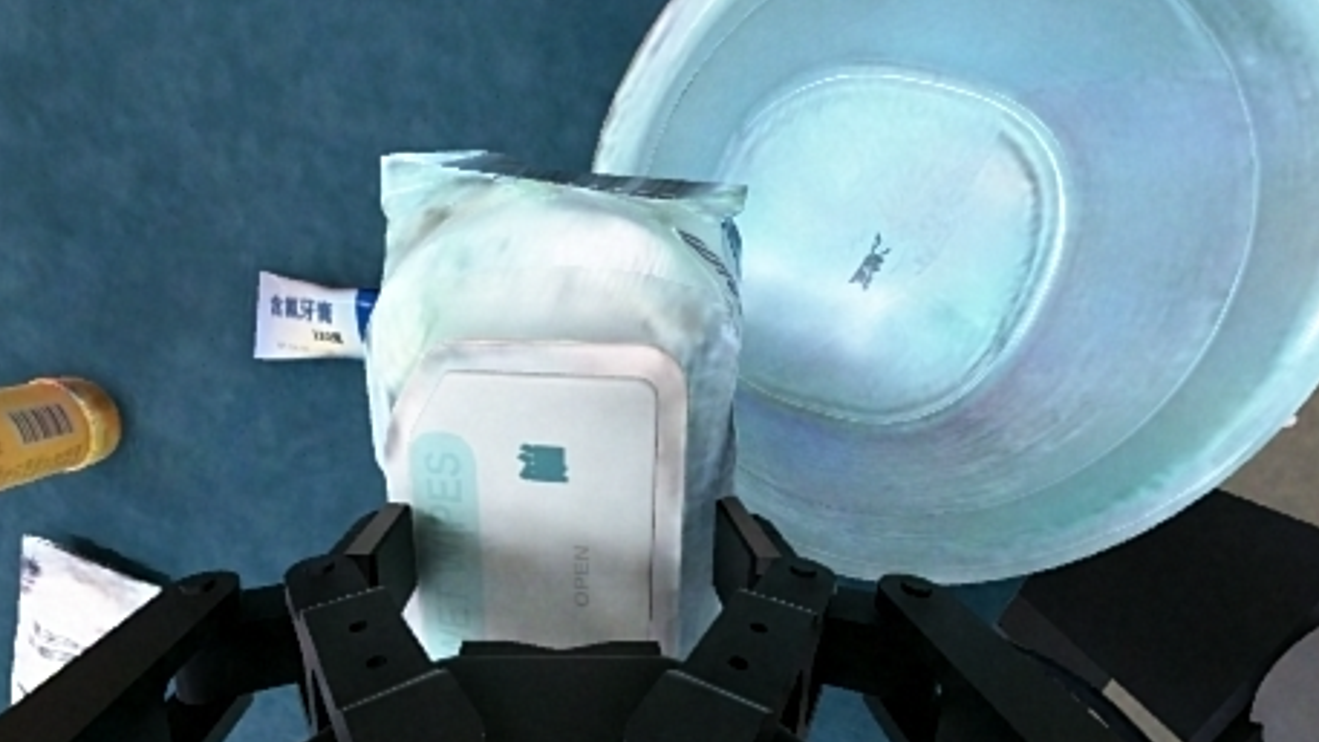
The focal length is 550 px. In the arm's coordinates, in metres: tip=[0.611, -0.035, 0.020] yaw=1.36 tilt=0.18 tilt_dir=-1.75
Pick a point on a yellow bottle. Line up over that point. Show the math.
Yellow bottle: pixel (85, 425)
Going straight down, the gripper lands at: (595, 460)
Gap right in the image ≈ -0.346 m
Gap up in the image ≈ -0.032 m (measured in the arm's xy plane; from this camera angle, the point appears above the landing spot)
Image right, in the arm's axes = (cos(yaw), sin(yaw)) = (cos(1.36), sin(1.36)) = (0.209, 0.978)
Image up, in the arm's axes = (-sin(yaw), cos(yaw)) = (-0.978, 0.209)
Move = gap right × image right + gap up × image up = -0.346 × (0.209, 0.978) + (-0.032) × (-0.978, 0.209) = (-0.041, -0.345) m
Target = tip + move = (0.611, -0.035) + (-0.041, -0.345) = (0.570, -0.380) m
Distance to move = √((-0.041)² + (-0.345)²) = 0.347 m
Lined up before the move (within 0.02 m)? 0.347 ≥ 0.02, so no
